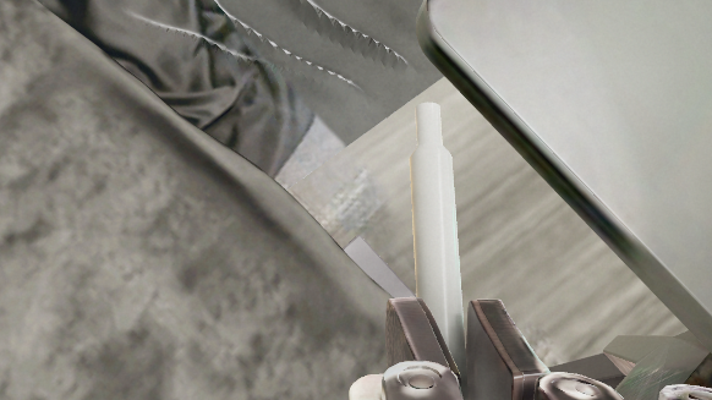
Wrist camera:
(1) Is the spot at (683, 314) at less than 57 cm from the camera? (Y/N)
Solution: Y
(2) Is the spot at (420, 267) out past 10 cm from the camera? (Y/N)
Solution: Y
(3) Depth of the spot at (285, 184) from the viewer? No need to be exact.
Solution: About 121 cm.
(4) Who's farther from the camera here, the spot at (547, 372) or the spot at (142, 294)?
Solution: The spot at (142, 294) is further away.
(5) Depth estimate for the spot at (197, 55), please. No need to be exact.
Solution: Approximately 124 cm.
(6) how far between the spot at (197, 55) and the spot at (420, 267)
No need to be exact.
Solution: Approximately 112 cm.
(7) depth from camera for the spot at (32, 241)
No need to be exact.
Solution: 26 cm or so.
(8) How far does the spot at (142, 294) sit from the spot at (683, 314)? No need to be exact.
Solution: 19 cm
